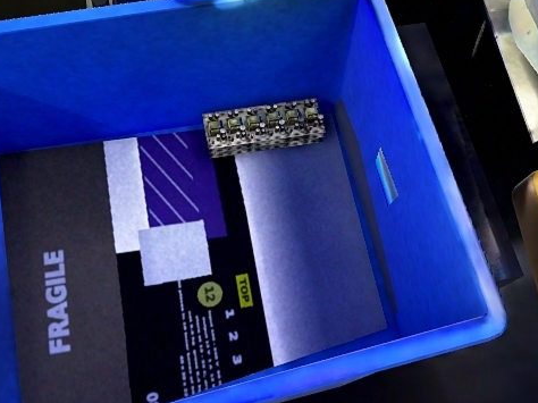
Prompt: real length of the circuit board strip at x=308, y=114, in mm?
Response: 201 mm or so.

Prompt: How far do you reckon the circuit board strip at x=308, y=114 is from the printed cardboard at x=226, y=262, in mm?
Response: 286 mm or so.

